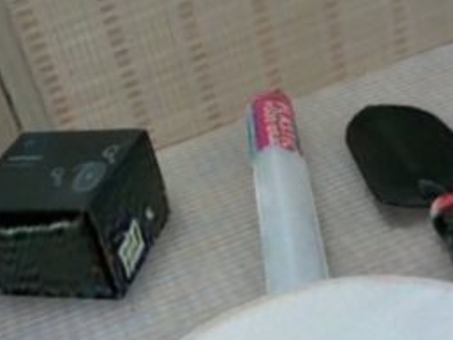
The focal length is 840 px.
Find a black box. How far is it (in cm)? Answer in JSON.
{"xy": [94, 243], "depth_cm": 55.9}
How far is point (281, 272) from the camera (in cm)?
51.4
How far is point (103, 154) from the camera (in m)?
0.601
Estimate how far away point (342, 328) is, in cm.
33.0
